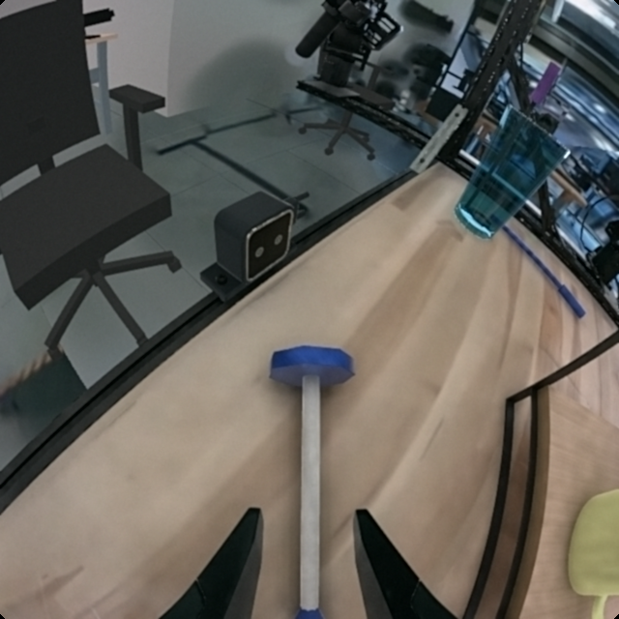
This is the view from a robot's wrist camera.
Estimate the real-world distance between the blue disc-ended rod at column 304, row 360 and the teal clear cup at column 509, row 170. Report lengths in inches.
A string stretched from the blue disc-ended rod at column 304, row 360 to the teal clear cup at column 509, row 170 would measure 11.8 in.
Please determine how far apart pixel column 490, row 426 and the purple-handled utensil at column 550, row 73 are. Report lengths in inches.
The direct distance between pixel column 490, row 426 and the purple-handled utensil at column 550, row 73 works out to 14.0 in.
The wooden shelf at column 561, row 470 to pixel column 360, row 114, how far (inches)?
The distance from the wooden shelf at column 561, row 470 to pixel column 360, row 114 is 23.5 in.
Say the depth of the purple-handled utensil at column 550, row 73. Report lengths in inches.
Relative to the camera, the purple-handled utensil at column 550, row 73 sits at a depth of 6.6 in.
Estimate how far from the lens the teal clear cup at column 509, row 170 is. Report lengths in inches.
The camera is separated from the teal clear cup at column 509, row 170 by 9.8 in.
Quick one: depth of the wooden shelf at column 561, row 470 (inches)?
The wooden shelf at column 561, row 470 lies at roughly 5.1 in from the camera.
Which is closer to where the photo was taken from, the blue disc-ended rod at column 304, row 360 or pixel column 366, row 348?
Of the blue disc-ended rod at column 304, row 360 and pixel column 366, row 348, the camera is closer to the blue disc-ended rod at column 304, row 360.
